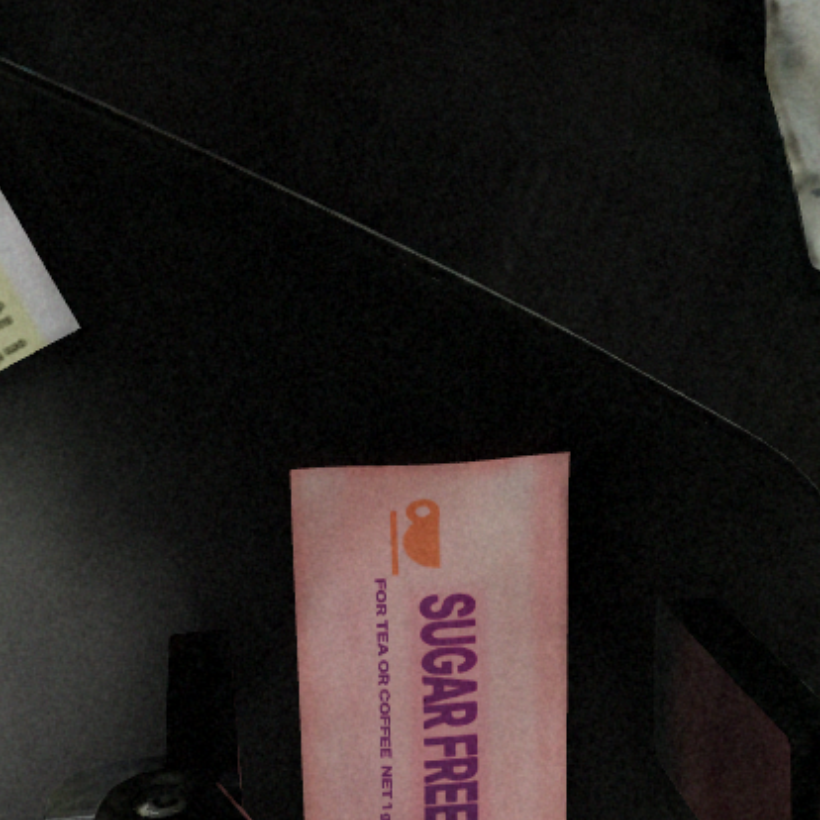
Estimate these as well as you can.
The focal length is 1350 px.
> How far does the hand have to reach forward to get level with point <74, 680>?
Around 0.7 cm
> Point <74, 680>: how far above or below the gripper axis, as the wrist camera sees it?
Down: 0.3 cm
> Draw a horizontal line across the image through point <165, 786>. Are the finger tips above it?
Yes
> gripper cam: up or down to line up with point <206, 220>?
Up
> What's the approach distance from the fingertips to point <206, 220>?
Around 0.8 cm
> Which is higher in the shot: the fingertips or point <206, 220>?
Point <206, 220>
